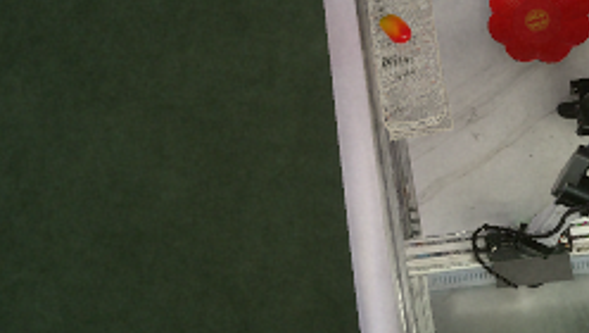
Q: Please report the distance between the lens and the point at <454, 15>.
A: Around 1.71 m.
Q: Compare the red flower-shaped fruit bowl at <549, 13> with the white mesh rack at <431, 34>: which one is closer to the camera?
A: The white mesh rack.
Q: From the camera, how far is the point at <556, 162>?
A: Around 1.63 m.
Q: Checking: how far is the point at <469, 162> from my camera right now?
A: Around 1.68 m.
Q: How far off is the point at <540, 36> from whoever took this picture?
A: Around 1.66 m.
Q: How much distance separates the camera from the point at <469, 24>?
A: Around 1.70 m.
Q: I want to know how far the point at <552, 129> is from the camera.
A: Around 1.64 m.
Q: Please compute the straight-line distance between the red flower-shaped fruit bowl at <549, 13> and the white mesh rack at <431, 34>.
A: Around 0.45 m.
